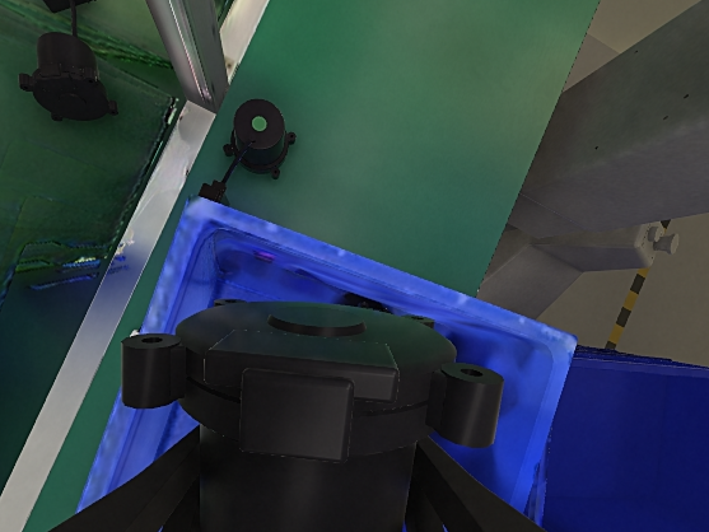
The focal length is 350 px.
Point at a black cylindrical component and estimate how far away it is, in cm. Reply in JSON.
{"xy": [279, 458], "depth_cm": 6.7}
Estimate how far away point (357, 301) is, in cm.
45.0
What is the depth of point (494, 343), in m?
0.389
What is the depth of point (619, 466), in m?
0.805
